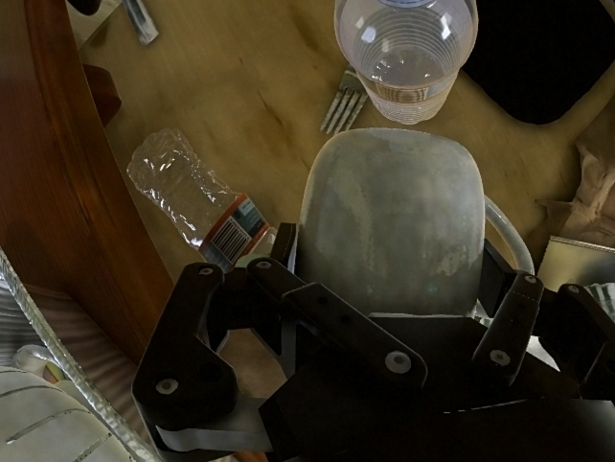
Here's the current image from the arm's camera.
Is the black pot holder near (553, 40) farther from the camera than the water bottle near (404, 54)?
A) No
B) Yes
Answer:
B)
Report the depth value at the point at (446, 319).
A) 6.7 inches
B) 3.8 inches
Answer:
B)
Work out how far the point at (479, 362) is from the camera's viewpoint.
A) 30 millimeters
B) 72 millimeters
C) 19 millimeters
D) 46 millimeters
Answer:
B)
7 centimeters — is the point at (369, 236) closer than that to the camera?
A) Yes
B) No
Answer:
B)
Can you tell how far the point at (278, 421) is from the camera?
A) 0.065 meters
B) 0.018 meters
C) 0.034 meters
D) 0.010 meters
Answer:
A)
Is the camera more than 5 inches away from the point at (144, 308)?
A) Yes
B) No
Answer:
A)
